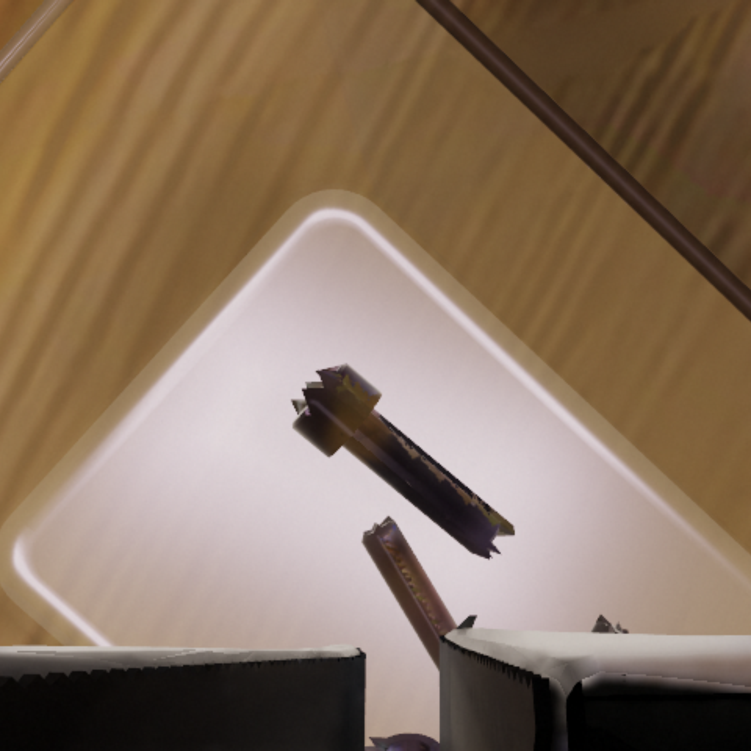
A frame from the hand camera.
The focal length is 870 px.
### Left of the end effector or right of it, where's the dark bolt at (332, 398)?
left

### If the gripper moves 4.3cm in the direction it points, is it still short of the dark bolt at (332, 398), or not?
no

